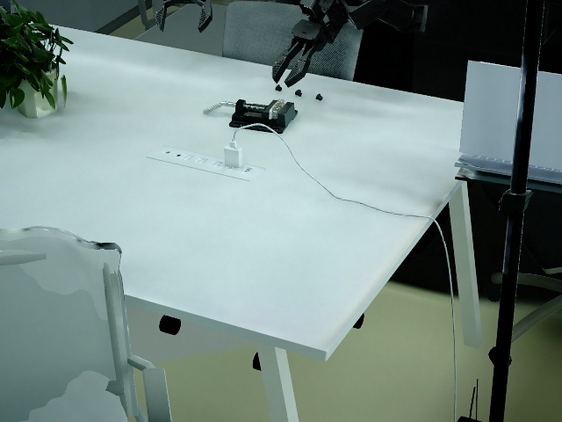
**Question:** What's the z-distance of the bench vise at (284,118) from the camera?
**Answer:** 333 cm.

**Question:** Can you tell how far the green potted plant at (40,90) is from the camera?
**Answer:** 329 cm.

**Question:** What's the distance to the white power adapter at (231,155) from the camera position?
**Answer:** 315 cm.

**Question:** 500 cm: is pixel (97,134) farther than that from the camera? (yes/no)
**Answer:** No.

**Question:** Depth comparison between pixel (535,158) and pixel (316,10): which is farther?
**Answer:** Pixel (316,10).

